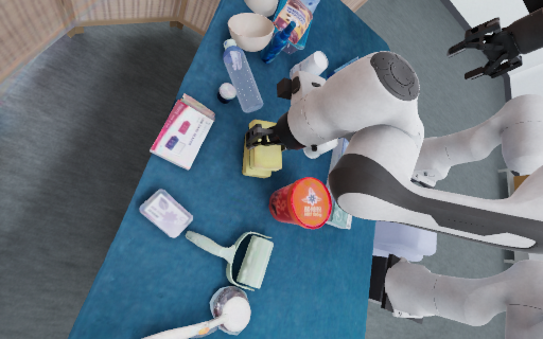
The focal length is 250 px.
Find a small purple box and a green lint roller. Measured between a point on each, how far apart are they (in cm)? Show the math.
Small purple box: pixel (159, 214), depth: about 47.8 cm
Green lint roller: pixel (259, 257), depth: about 54.3 cm
Gap across the image: about 21.7 cm
Depth gap = 54.3 - 47.8 = 6.5 cm
Straight-line distance = sqrt(gap across the image^2 + depth gap^2) = sqrt(21.7^2 + 6.5^2) = 22.7 cm
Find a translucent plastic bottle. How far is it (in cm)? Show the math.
Pixel: (246, 88)
Edges: (232, 82), (252, 74)
Span in the image = sqrt((252 - 232)^2 + (82 - 74)^2) = 22 px
Physical span: about 5.3 cm
Distance from the camera = focal length * physical span / span in the image = 250 * 5.3 / 22 = 60.2 cm
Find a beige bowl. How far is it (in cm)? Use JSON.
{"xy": [241, 28], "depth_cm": 68.1}
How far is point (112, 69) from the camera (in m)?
1.202
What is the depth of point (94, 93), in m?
1.144
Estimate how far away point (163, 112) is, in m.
1.286
